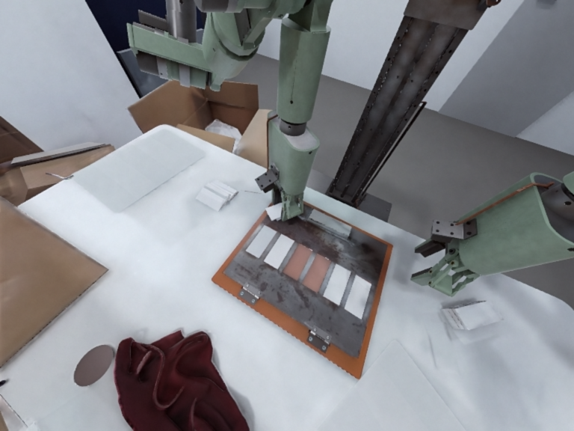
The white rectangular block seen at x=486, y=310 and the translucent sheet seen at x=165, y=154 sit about 85 centimeters from each other.
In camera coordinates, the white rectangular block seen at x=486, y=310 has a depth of 34 centimeters.
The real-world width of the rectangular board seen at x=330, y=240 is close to 31 centimeters.
